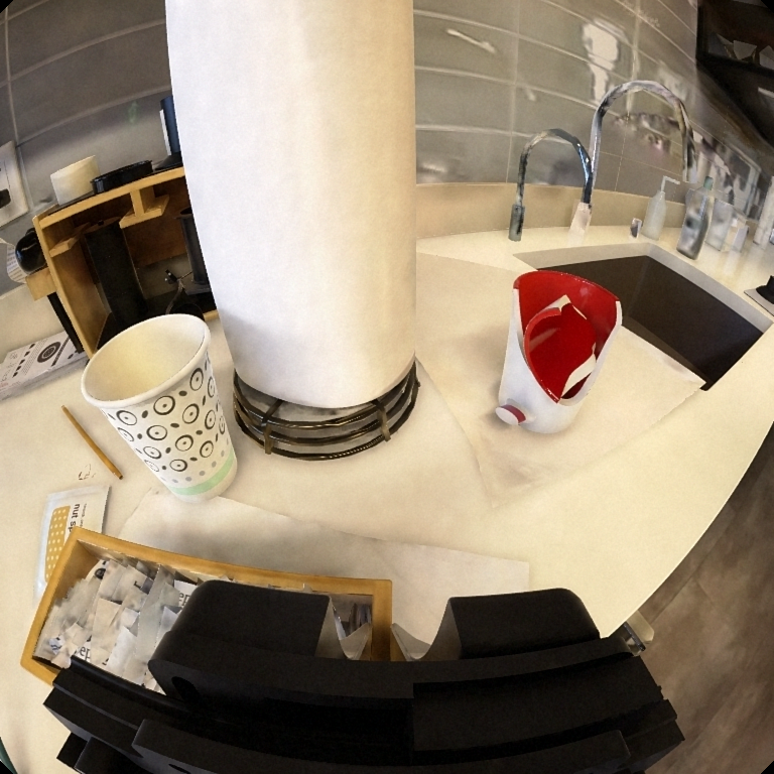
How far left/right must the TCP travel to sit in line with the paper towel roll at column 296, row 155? For the paper towel roll: 1.5 in left.
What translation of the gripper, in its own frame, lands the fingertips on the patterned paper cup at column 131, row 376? You'd move 6.9 in left, 3.4 in up and 4.2 in forward.
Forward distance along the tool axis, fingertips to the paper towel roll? Approx. 2.4 in.
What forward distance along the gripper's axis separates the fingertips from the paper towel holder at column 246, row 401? 6.1 in or so.
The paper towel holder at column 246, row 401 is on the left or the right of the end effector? Left, that's it.
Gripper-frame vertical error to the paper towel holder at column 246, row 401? Should be 2.2 in up.
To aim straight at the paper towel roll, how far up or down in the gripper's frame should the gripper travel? 7.8 in up relative to the gripper axis.
